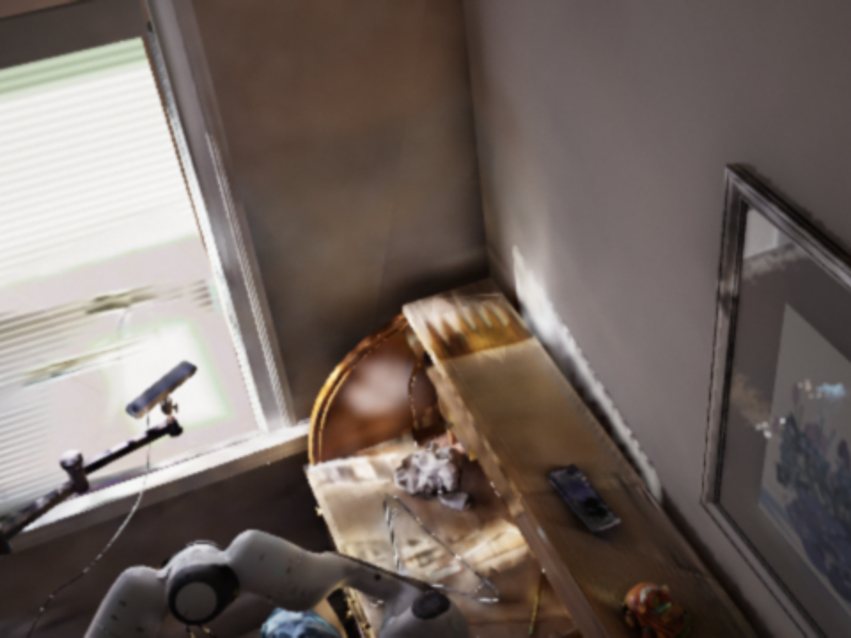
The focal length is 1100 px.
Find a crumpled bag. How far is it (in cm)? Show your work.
Location: (426, 474)
Edges: (429, 497), (448, 446)
Apparent size = √((448 − 429)² + (497 − 446)²) = 54 px
Real size ≈ 13.8 cm
Depth = focal length × real size / apparent size = 1100 × 13.8 / 54 = 281.1 cm
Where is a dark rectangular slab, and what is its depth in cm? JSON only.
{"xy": [578, 491], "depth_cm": 216.8}
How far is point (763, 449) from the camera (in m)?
1.728
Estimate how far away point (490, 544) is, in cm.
263.2
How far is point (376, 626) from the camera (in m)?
2.475
